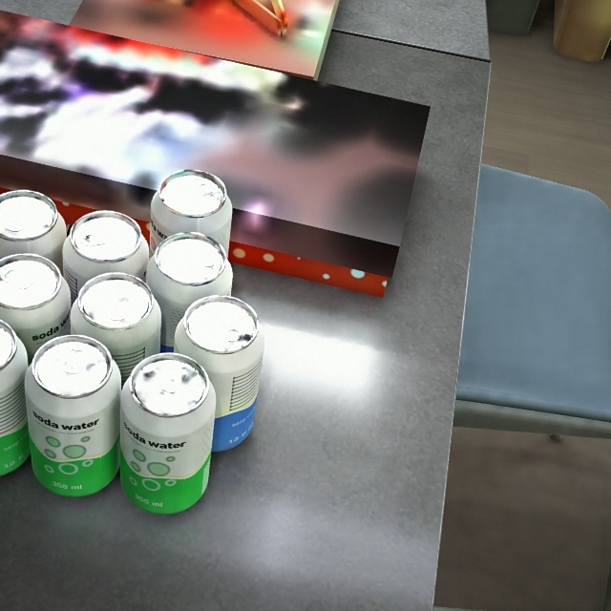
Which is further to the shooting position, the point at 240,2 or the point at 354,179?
the point at 240,2

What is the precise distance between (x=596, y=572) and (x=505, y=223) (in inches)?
27.86

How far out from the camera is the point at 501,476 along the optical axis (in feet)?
6.951

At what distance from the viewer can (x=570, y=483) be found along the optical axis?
6.979ft

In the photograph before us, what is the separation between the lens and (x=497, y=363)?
1485mm

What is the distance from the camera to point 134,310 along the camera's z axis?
2.715 ft

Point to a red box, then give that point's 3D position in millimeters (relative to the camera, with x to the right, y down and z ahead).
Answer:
[289,266], at (-14, -35, 1029)

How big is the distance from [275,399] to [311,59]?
1.378 ft

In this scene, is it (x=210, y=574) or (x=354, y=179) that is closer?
(x=210, y=574)

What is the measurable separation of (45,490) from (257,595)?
178 mm

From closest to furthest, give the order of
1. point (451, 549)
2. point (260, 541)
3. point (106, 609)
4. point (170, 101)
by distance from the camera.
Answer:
point (106, 609), point (260, 541), point (170, 101), point (451, 549)

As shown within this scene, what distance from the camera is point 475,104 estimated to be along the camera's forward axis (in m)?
1.250

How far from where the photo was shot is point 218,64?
1.127 meters

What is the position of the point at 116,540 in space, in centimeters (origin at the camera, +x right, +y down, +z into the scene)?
(-13.7, 17.1, 83.2)

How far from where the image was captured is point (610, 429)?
1413mm

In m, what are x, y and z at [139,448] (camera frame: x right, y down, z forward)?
(-0.114, 0.098, 0.789)

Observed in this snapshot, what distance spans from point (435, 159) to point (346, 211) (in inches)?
8.32

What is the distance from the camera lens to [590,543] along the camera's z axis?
6.699ft
